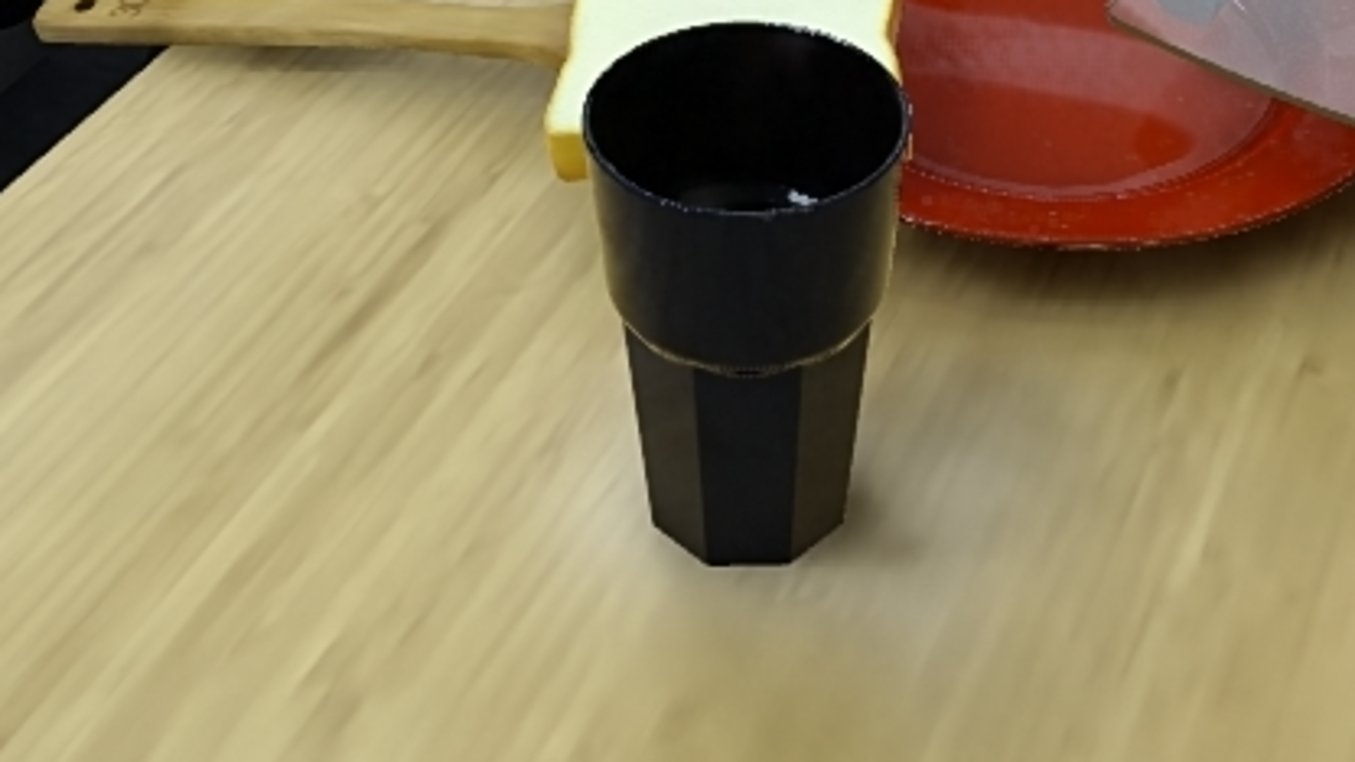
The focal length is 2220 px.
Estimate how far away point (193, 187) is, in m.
0.696
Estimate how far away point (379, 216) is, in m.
0.689
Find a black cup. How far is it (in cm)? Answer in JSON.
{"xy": [698, 229], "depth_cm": 49.8}
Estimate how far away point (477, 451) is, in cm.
61.2
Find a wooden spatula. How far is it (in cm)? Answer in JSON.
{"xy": [307, 11], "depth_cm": 74.4}
